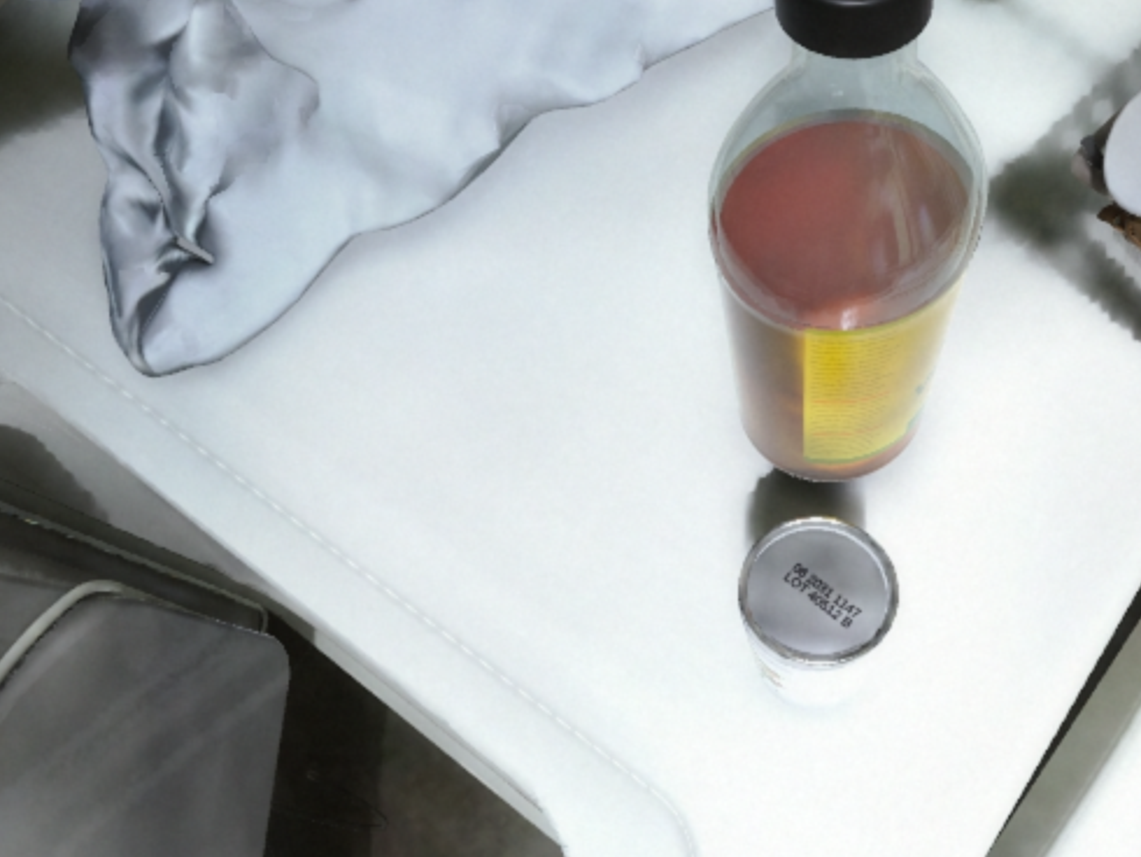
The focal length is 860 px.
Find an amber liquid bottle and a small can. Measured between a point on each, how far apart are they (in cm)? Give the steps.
Amber liquid bottle: at (853, 324), depth ~ 21.4 cm
Small can: at (820, 639), depth ~ 22.1 cm
Gap in the image plane ~ 8.0 cm
Depth gap = 22.1 - 21.4 = 0.7 cm
Straight-line distance = sqrt(gap in the image plane**2 + depth gap**2) = sqrt(8.0**2 + 0.7**2) = 8.0 cm
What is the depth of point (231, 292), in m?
0.381
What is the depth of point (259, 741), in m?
0.752
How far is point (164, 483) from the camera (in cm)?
42.1
